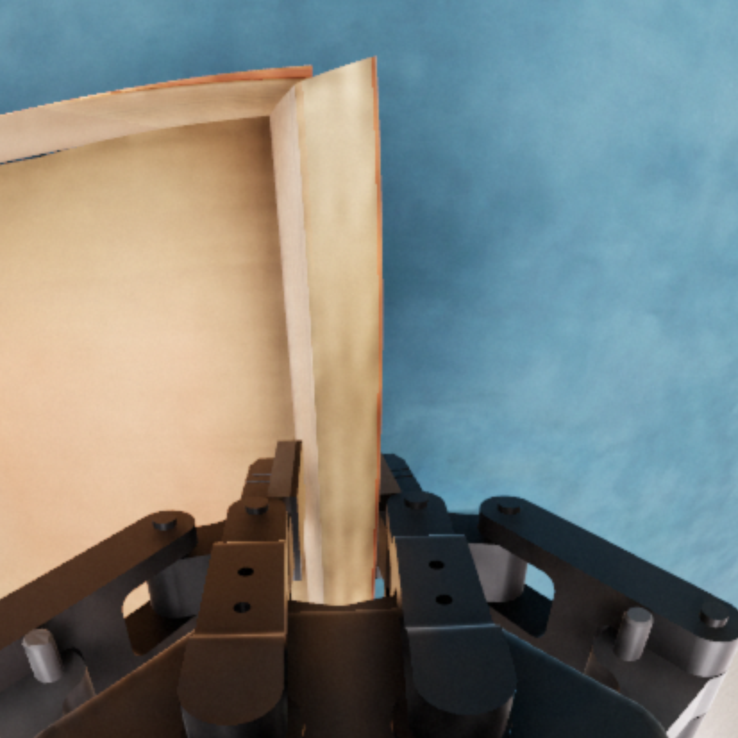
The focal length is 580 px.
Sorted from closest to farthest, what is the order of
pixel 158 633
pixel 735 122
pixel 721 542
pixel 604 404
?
pixel 158 633 < pixel 735 122 < pixel 604 404 < pixel 721 542

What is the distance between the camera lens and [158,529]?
0.10 m

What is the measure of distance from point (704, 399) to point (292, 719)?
245 mm

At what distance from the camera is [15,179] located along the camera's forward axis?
0.16m

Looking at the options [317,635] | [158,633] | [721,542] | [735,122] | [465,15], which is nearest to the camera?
[317,635]

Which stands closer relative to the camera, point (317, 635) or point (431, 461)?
point (317, 635)

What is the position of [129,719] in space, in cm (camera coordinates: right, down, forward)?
(-2.9, 4.3, 5.8)

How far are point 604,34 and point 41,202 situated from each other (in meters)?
0.20

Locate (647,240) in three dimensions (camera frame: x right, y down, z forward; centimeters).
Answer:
(10.8, -5.0, 20.2)

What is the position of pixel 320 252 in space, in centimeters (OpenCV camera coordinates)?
(-0.7, -1.8, 8.6)

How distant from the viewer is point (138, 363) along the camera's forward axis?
196mm

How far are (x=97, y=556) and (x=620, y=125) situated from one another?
20.5cm

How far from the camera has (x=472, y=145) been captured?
182 millimetres

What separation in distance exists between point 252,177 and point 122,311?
0.213 feet

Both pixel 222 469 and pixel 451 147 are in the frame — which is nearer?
pixel 451 147

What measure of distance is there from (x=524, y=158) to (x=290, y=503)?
139mm

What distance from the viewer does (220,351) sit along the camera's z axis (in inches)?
7.76

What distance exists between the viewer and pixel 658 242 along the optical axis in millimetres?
203

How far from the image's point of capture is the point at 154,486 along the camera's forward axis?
0.22m

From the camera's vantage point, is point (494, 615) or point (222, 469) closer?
point (494, 615)

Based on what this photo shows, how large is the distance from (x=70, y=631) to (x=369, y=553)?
0.06 meters

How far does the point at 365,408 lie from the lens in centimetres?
9.9

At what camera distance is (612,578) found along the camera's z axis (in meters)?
0.09
